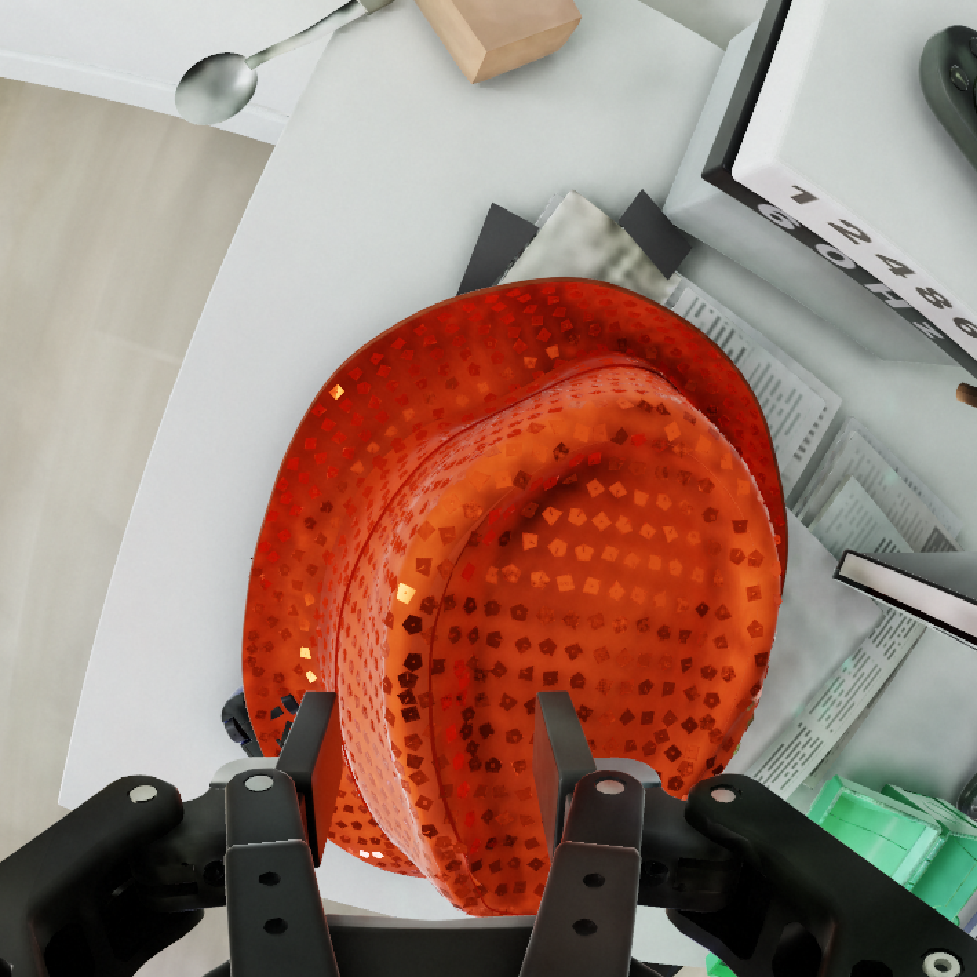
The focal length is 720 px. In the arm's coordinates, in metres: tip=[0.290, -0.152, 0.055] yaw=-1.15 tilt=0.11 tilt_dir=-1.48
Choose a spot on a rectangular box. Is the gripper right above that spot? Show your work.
Rectangular box: at (743, 170)
Where the gripper would land: (425, 678)
Error right in the image ≈ 0.091 m
Error up in the image ≈ 0.138 m
Image right, in the arm's axes = (cos(yaw), sin(yaw)) = (cos(-1.15), sin(-1.15)) = (0.408, -0.913)
Image up, in the arm's axes = (-sin(yaw), cos(yaw)) = (0.913, 0.408)
Move = error right × image right + error up × image up = 0.091 × (0.408, -0.913) + 0.138 × (0.913, 0.408) = (0.163, -0.027) m
Goal = tip + move = (0.290, -0.152) + (0.163, -0.027) = (0.453, -0.179) m
Length of the move = √(0.163² + (-0.027)²) = 0.165 m
Lined up (within 0.02 m)? 0.165 ≥ 0.02, so no
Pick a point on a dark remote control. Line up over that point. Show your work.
Dark remote control: at (973, 109)
Where the gripper would land: (425, 678)
Error right in the image ≈ 0.157 m
Error up in the image ≈ 0.165 m
Image right, in the arm's axes = (cos(yaw), sin(yaw)) = (cos(-1.15), sin(-1.15)) = (0.408, -0.913)
Image up, in the arm's axes = (-sin(yaw), cos(yaw)) = (0.913, 0.408)
Move = error right × image right + error up × image up = 0.157 × (0.408, -0.913) + 0.165 × (0.913, 0.408) = (0.215, -0.076) m
Goal = tip + move = (0.290, -0.152) + (0.215, -0.076) = (0.505, -0.228) m
Length of the move = √(0.215² + (-0.076)²) = 0.228 m
Lined up to begin with (within 0.02 m)? 0.228 ≥ 0.02, so no
